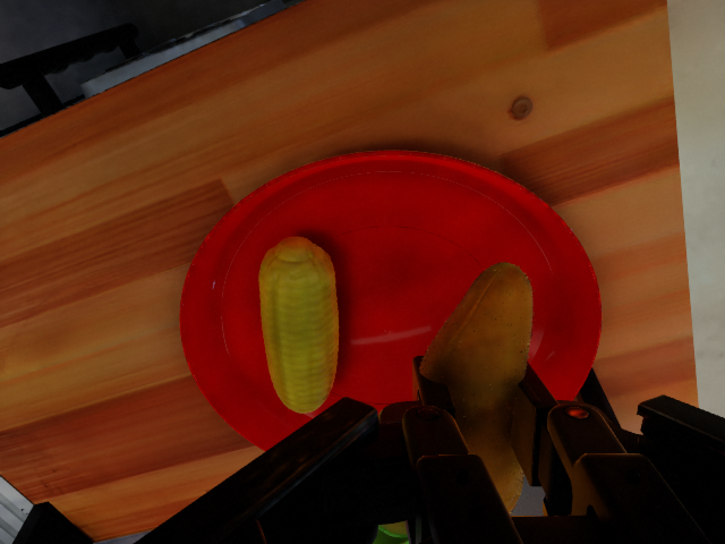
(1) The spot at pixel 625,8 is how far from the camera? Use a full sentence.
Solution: Seen from the camera, the spot at pixel 625,8 lies at a depth of 7 inches.
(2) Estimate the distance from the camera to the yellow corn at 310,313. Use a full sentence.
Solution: The distance between the lens and the yellow corn at 310,313 is 8 inches.
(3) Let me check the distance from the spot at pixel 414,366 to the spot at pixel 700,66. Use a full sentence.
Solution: Going straight from the spot at pixel 414,366 to the spot at pixel 700,66 covers 31 inches.
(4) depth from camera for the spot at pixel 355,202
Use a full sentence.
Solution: The spot at pixel 355,202 has a depth from the camera of 9 inches.
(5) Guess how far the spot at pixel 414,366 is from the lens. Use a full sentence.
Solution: The depth at the spot at pixel 414,366 is 6 inches.
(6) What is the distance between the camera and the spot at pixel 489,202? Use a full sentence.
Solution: The z-distance from the camera to the spot at pixel 489,202 is 8 inches.
